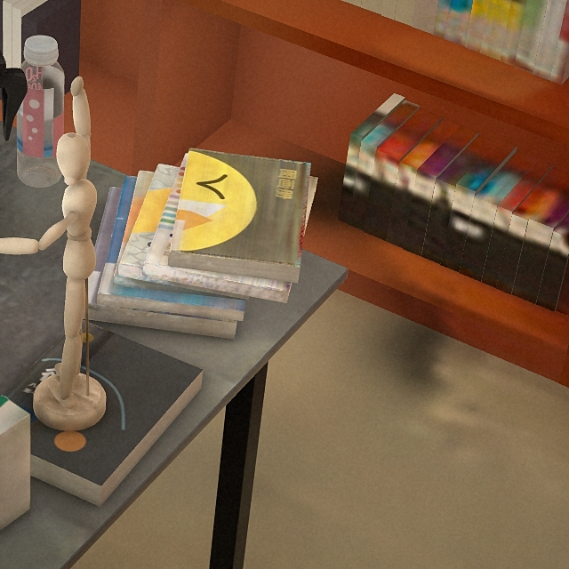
Tell me whether pixel (27, 439) is closer to the camera than the blue book at pixel (118, 293). Write 1 for yes and 0 for no.
1
I need the actual distance from the grey book at pixel (220, 227) to the blue book at pixel (118, 293), not the on-screen one.
0.14 meters.
Estimate depth: the grey book at pixel (220, 227).
1.93 meters.
How far away from the viewer does the white book at pixel (187, 276) sit?
1.90 meters.
Pixel (271, 181) is how far from the white book at pixel (187, 276)?
0.18 meters.
Depth to pixel (261, 380), please.
2.13 meters.
